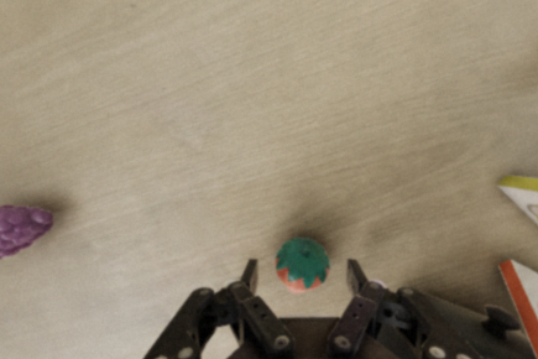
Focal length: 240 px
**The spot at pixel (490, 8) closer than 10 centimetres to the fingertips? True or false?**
False.

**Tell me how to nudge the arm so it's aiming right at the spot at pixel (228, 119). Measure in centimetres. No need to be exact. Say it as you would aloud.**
Six centimetres to the left and twelve centimetres up.

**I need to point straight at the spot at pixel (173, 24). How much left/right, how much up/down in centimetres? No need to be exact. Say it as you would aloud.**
Ten centimetres to the left and twenty centimetres up.

